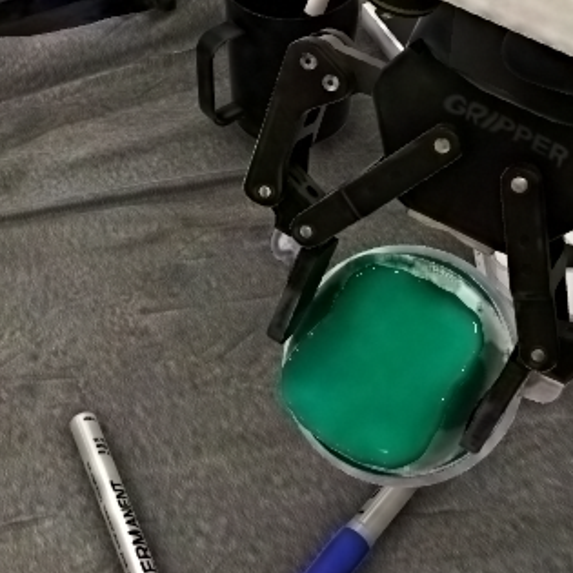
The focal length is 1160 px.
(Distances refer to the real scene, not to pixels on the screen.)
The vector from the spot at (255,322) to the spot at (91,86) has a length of 23.7 cm.
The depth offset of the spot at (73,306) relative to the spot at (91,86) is -12.6 cm.
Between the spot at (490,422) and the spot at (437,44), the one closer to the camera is the spot at (437,44).
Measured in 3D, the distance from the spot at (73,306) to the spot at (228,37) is 18.2 cm.
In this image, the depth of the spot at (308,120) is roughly 39.5 cm.
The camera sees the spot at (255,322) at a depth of 65.0 cm.
